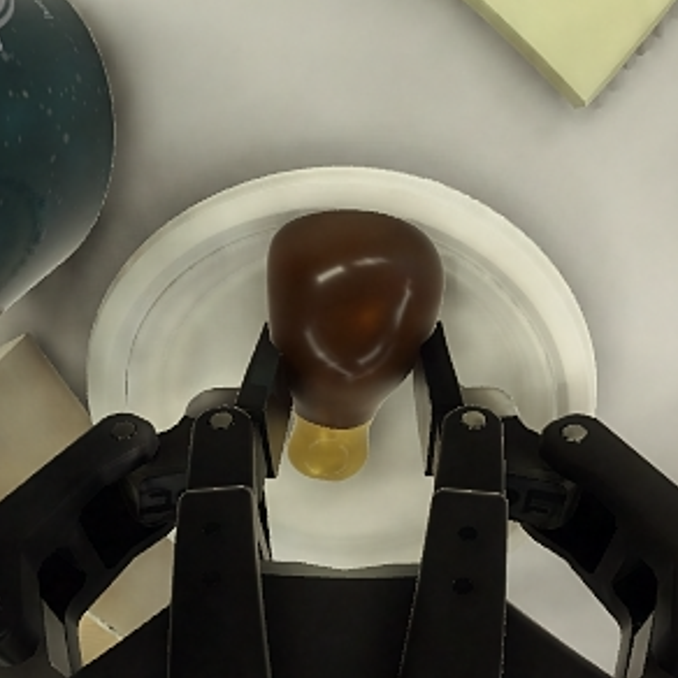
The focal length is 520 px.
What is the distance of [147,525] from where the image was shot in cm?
10.2

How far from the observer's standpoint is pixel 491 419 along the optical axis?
96 mm

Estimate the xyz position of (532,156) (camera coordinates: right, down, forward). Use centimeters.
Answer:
(5.0, -4.6, 12.2)

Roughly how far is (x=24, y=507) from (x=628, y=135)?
6.31 inches

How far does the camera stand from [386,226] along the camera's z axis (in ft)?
0.373

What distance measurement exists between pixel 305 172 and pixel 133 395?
83mm

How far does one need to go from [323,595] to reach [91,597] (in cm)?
5.1

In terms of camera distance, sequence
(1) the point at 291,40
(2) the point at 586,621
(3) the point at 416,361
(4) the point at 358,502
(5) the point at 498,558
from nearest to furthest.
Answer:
(5) the point at 498,558 → (1) the point at 291,40 → (3) the point at 416,361 → (4) the point at 358,502 → (2) the point at 586,621

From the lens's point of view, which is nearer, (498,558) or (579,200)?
(498,558)

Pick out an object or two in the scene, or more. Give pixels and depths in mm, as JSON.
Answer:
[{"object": "brown toy drumstick", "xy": [379, 279], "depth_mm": 110}]

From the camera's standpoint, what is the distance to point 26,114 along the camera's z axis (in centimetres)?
8.2

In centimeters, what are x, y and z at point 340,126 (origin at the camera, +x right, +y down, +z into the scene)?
(0.0, -5.2, 12.1)

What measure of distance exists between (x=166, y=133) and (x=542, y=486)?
0.121 meters

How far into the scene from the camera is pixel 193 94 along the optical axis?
118 mm

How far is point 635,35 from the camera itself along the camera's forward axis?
0.304ft

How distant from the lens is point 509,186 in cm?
12.6

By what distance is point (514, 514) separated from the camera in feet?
0.320

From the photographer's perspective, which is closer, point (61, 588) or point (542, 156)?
point (61, 588)
